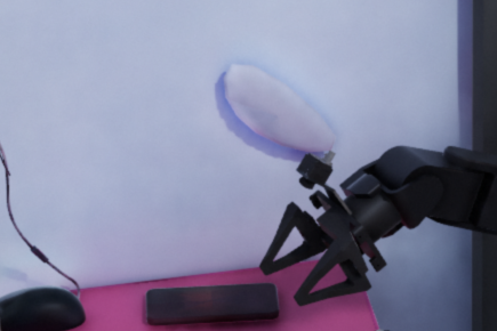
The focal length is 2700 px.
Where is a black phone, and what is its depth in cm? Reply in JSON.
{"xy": [264, 306], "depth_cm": 312.2}
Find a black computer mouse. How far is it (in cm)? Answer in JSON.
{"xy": [67, 309], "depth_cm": 310.6}
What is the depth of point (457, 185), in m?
2.891
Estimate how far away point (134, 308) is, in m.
3.152
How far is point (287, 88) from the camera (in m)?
3.107
